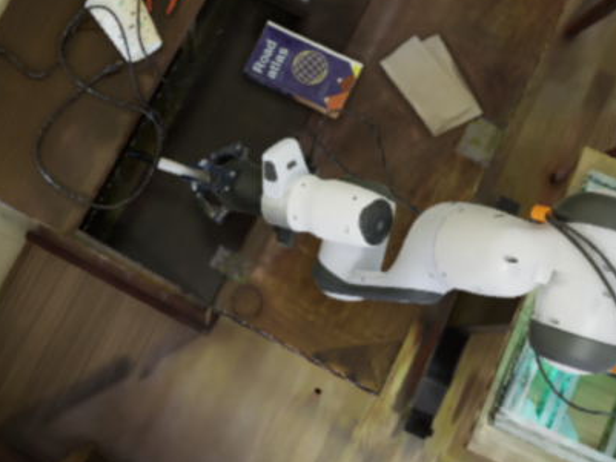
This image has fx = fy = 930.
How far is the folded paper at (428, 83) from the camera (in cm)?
173.5
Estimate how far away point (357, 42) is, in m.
1.738
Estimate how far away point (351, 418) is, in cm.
240.3
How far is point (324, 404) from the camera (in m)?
2.410
